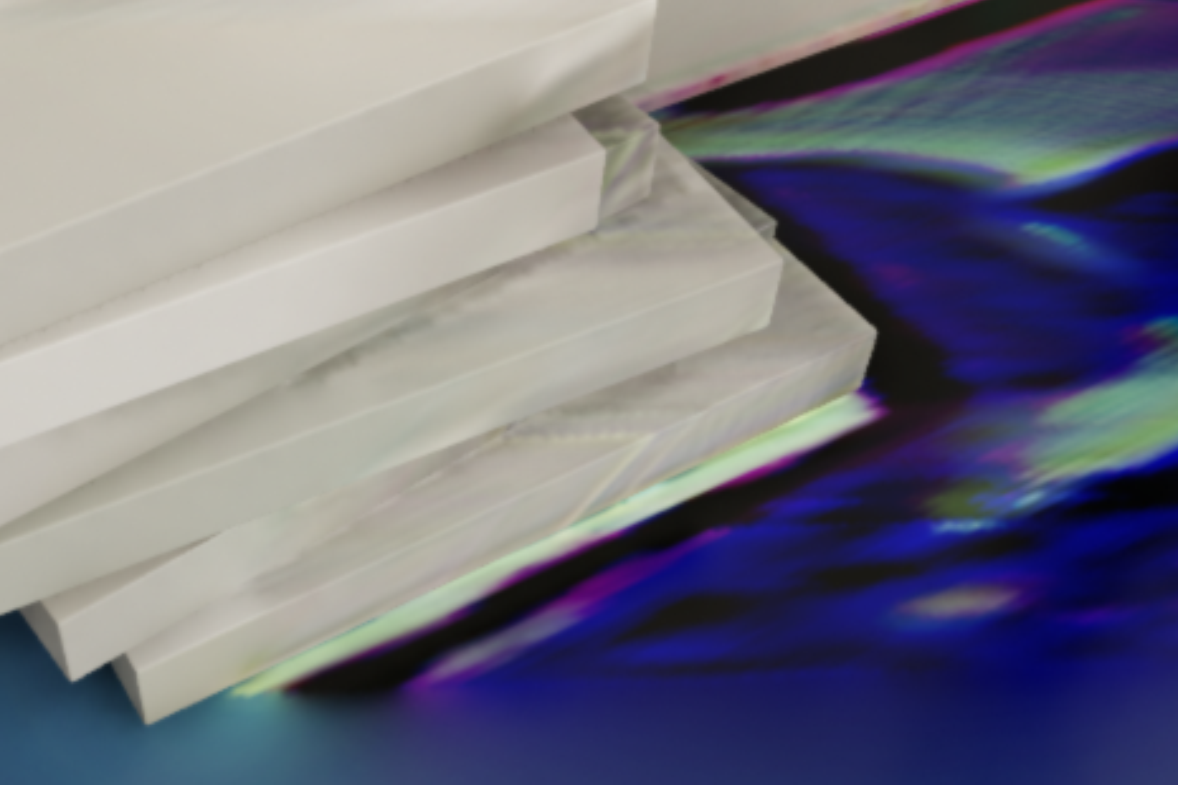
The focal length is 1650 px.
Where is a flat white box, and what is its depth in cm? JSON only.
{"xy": [670, 424], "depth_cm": 29.3}
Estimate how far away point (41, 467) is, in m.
0.233
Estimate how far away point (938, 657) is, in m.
0.278
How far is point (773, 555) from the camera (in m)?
0.293
